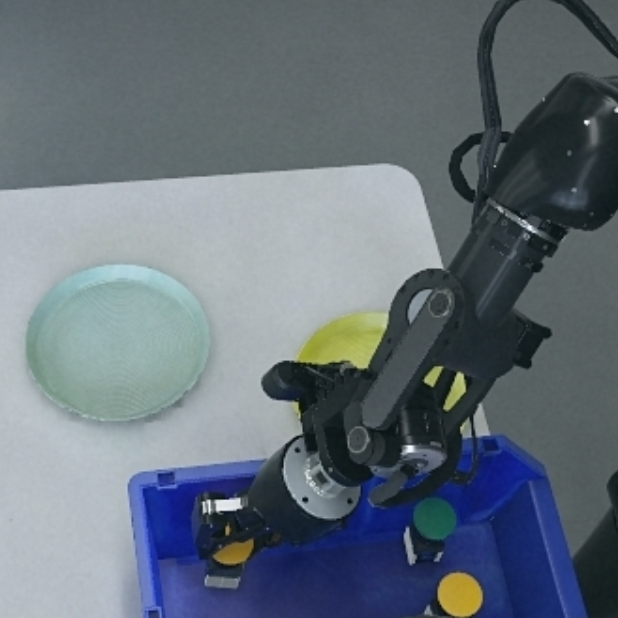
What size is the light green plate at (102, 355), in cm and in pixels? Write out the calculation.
Actual size ~ 19.0 cm
Edges: (24, 341), (209, 341)
Size in the image = 209 - 24 = 185 px
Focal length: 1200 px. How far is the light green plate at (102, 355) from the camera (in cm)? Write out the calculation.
Depth = focal length * actual size / size in the image = 1200 * 19.0 / 185 = 123.2 cm
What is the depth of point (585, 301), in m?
2.27
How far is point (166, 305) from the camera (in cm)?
129.4
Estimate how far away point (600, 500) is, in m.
2.04
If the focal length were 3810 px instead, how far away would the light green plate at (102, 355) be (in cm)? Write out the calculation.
Depth = focal length * actual size / size in the image = 3810 * 19.0 / 185 = 391.3 cm
